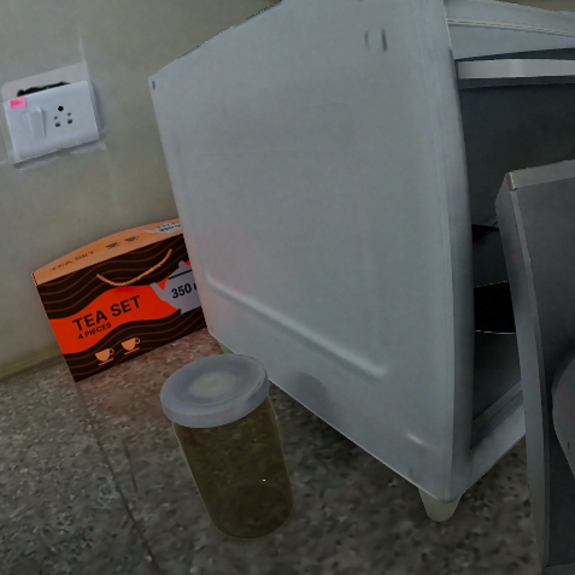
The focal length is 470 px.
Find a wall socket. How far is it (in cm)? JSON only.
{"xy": [72, 110], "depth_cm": 57.4}
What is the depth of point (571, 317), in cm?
13.2
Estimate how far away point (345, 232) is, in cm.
25.6
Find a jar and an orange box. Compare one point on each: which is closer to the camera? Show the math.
Jar: pixel (256, 499), depth: about 28.3 cm
Orange box: pixel (69, 293), depth: about 54.0 cm
Compare the depths: 28.3 < 54.0
Answer: jar
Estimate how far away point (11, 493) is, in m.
0.373
